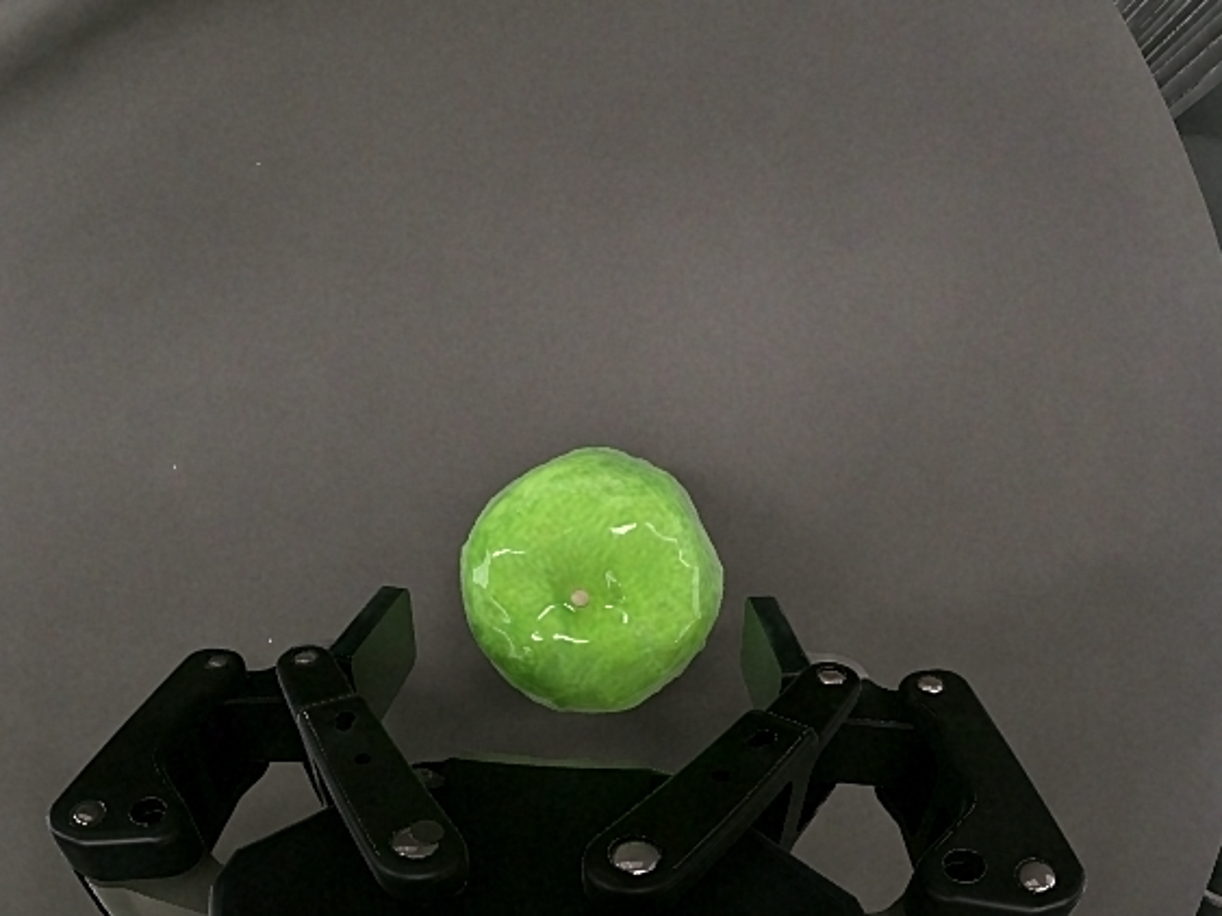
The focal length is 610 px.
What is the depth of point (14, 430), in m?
0.218
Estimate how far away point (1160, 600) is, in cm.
19.4
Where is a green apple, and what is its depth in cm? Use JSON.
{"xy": [628, 563], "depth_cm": 13.6}
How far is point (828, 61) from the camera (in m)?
0.231
